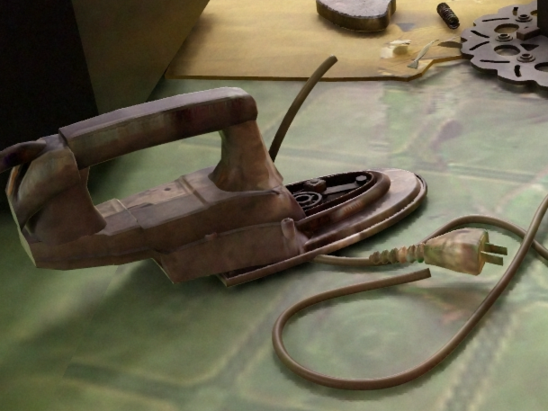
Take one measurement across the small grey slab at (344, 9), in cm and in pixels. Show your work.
Real size ≈ 9.5 cm
Endpoints: (316, 9), (395, 9)
Size in pixels = 395 - 316 = 79 px
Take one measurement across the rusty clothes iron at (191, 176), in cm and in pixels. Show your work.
Real size ≈ 12.2 cm
Endpoints: (172, 96), (215, 274)
Size in pixels = √((215 - 172)² + (274 - 96)²) = 183 px
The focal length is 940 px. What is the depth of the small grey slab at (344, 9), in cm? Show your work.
Distance = focal length × real size / size in pixels = 940 × 9.5 / 79 = 113.0 cm
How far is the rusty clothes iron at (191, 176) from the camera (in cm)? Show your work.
Distance = focal length × real size / size in pixels = 940 × 12.2 / 183 = 62.7 cm
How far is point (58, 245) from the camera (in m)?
0.590
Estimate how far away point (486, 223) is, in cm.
69.4
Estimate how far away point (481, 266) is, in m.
0.618
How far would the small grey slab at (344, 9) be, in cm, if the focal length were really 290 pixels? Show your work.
Distance = focal length × real size / size in pixels = 290 × 9.5 / 79 = 34.9 cm
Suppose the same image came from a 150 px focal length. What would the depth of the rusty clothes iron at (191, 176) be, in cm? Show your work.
Distance = focal length × real size / size in pixels = 150 × 12.2 / 183 = 10.0 cm
